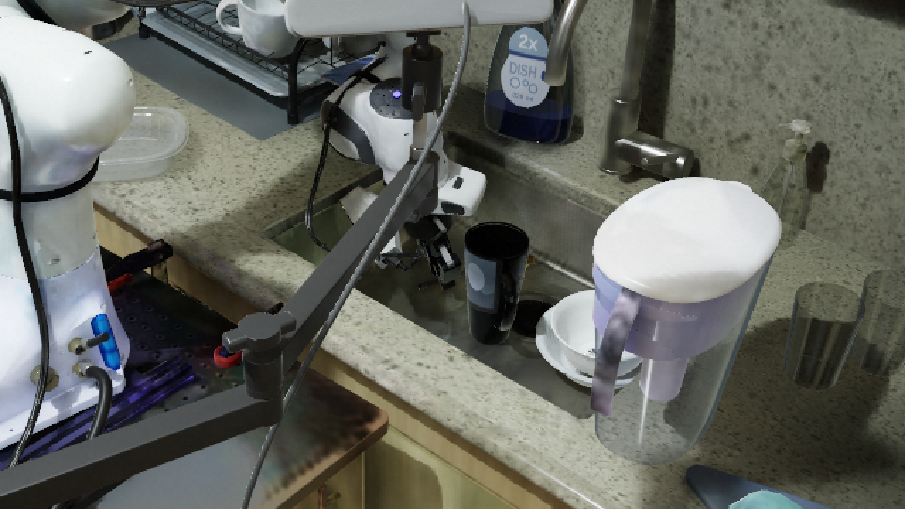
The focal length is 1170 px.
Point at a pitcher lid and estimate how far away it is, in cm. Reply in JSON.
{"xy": [683, 224], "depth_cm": 110.7}
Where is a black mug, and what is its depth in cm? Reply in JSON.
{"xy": [492, 300], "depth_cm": 154.5}
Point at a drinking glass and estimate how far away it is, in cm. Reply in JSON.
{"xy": [827, 348], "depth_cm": 128.1}
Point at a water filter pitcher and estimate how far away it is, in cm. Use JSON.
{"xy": [656, 400], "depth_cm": 113.8}
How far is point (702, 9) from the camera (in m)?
1.55
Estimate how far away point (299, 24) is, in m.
0.74
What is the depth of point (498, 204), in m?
1.79
